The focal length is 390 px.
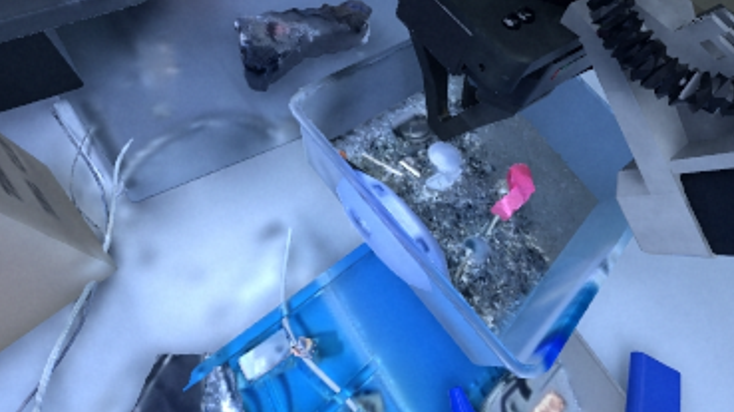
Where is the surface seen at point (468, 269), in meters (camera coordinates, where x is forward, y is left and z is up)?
(0.205, -0.055, -0.031)

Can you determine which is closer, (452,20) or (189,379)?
(452,20)

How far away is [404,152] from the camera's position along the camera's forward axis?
231 mm

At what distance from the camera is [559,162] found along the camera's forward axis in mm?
235

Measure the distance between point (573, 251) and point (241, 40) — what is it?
225mm

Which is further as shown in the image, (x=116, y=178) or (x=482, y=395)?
(x=116, y=178)

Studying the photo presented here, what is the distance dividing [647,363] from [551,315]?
0.07 metres

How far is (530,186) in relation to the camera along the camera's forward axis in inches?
8.58

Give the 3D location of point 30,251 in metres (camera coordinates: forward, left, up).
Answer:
(0.151, 0.120, -0.015)

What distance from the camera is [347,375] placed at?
188 millimetres

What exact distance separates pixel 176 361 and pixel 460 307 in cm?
12.3

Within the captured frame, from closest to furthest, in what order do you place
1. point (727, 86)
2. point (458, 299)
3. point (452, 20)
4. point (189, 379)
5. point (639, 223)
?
point (727, 86) < point (452, 20) < point (639, 223) < point (458, 299) < point (189, 379)

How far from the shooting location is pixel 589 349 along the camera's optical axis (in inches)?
7.77

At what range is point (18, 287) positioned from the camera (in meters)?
0.16

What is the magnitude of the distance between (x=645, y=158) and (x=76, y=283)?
227 mm

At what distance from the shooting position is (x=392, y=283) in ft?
0.68

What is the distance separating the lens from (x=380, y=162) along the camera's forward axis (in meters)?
0.22
